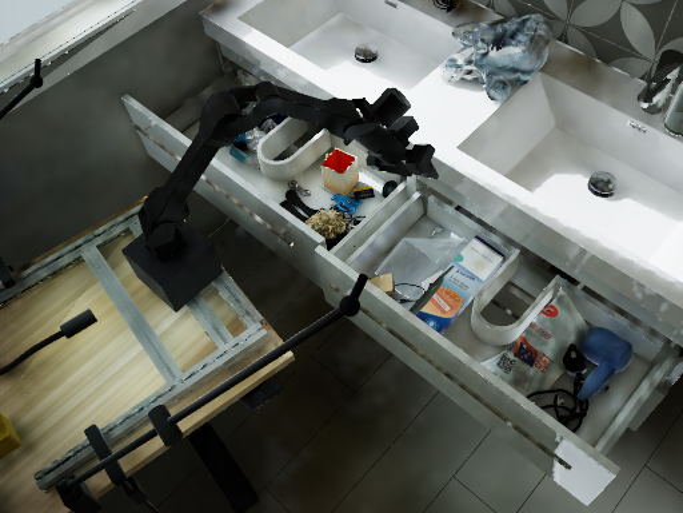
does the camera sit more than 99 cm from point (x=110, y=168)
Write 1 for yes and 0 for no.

1

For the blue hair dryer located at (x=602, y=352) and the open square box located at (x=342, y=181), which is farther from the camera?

the open square box

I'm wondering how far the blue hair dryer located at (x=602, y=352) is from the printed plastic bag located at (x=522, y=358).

17 cm

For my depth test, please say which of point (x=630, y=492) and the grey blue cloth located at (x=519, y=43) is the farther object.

point (x=630, y=492)

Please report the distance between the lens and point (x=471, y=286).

157 cm

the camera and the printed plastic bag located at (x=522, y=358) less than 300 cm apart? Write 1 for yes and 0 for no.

1

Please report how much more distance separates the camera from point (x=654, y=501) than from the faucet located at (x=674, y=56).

49 cm

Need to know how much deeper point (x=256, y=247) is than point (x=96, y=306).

97 cm

